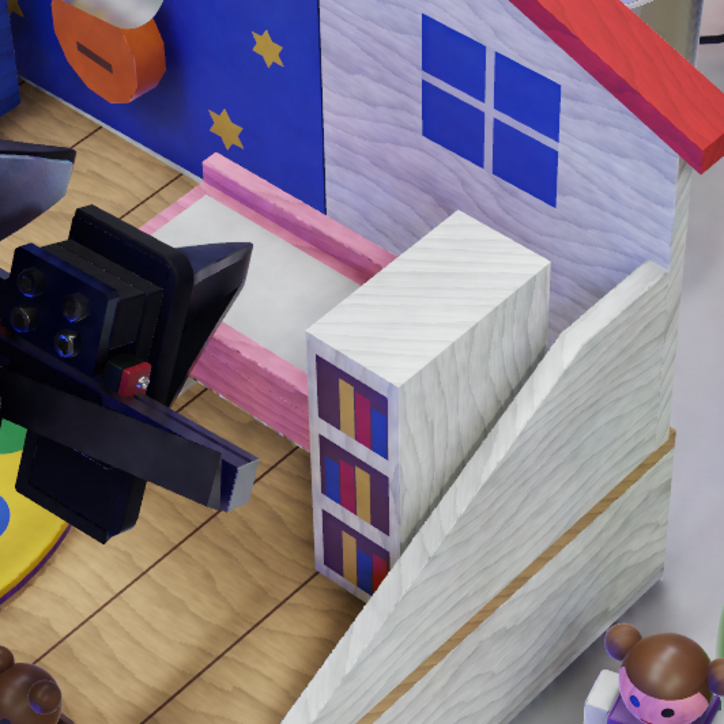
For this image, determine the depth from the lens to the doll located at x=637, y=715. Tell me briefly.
57.5 cm.
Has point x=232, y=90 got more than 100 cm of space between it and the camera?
no
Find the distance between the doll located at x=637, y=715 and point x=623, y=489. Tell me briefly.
Approximately 9.3 cm.
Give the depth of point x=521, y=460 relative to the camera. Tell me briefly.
60.7 cm, roughly.
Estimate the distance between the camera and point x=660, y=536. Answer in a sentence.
It's roughly 68.9 cm from the lens.
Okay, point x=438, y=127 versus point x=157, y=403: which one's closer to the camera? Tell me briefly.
Going with point x=157, y=403.
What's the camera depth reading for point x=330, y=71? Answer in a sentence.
The camera is 66.5 cm from point x=330, y=71.
